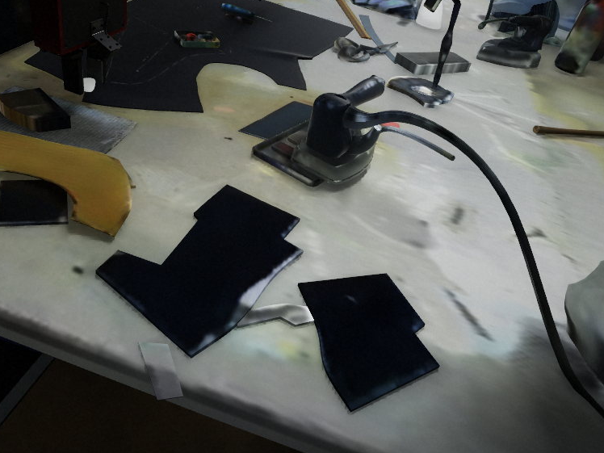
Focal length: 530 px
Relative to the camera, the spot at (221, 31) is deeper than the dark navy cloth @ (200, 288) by 65.5cm.
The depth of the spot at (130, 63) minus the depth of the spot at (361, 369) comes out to 45.9cm.
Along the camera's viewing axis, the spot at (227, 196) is 73.0cm out.
